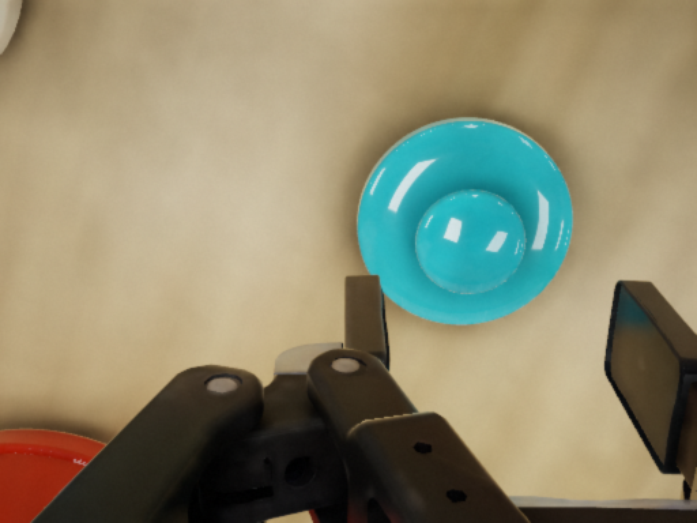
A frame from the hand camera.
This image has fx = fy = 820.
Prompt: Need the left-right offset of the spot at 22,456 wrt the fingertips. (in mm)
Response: Left: 124 millimetres

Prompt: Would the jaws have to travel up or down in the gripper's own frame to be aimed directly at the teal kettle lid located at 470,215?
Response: Up

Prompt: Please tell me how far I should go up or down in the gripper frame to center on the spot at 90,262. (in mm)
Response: Down: 11 millimetres

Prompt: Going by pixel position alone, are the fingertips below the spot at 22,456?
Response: No

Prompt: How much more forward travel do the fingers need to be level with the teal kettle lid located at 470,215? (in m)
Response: 0.032 metres

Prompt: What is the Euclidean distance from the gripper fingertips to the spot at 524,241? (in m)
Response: 0.036 metres

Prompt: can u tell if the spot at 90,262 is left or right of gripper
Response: Left

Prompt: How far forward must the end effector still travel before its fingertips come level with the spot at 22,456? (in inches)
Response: 1.6 inches

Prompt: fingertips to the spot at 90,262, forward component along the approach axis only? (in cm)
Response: 5.6 centimetres

